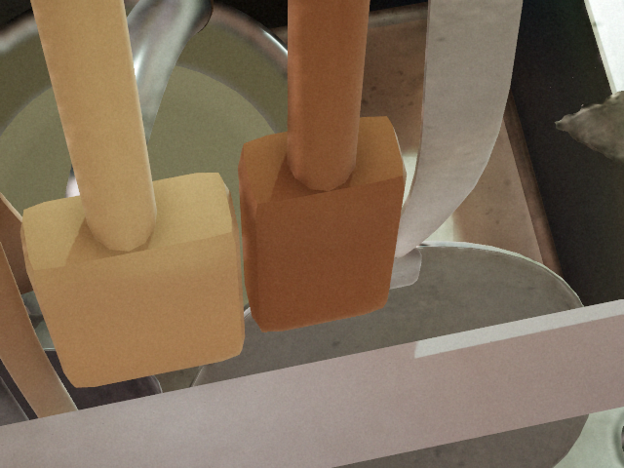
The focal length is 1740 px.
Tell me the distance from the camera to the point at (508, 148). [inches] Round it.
About 46 inches.

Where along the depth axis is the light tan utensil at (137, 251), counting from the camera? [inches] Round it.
About 15 inches.

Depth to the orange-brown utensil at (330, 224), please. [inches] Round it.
About 16 inches.

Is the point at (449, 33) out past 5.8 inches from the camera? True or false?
True.

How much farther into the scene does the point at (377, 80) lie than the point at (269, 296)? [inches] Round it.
About 29 inches.

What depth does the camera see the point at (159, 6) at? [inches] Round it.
About 25 inches.

